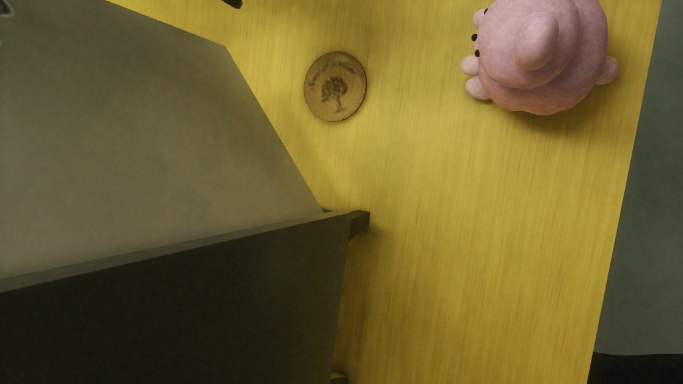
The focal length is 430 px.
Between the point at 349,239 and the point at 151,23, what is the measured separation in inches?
13.61

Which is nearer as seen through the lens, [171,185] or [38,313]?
[38,313]

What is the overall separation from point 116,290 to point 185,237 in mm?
82

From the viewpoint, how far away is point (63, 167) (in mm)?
261

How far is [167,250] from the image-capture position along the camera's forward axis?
265 mm

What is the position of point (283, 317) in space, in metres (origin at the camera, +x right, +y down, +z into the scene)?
(-0.053, 0.116, 0.399)

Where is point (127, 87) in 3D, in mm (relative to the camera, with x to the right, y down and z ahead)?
(-175, -86, 351)

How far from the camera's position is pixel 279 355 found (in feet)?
1.32

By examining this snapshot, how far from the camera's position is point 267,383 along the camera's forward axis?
1.281 feet

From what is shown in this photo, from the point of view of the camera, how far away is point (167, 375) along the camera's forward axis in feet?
0.90

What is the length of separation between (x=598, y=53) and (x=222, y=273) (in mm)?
385

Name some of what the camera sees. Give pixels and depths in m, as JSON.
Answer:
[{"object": "round cork coaster", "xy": [336, 92], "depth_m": 0.631}]

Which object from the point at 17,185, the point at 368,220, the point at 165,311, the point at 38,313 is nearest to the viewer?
the point at 38,313

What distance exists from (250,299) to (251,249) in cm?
4.2

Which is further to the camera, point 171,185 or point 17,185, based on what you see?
point 171,185

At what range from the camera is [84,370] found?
8.63 inches

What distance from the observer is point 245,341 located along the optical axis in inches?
13.66

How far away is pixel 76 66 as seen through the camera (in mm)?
319
